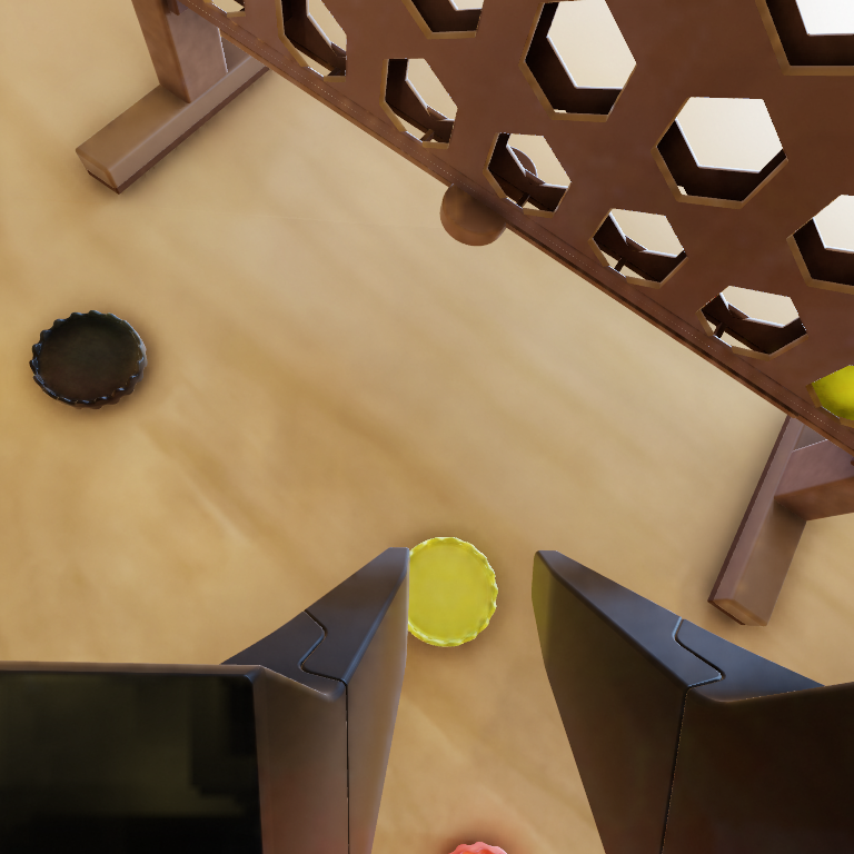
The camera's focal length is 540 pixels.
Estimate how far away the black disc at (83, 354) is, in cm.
17.8
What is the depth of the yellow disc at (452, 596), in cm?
16.0
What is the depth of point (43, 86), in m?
0.205
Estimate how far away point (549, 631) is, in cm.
9.1
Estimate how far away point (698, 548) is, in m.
0.189
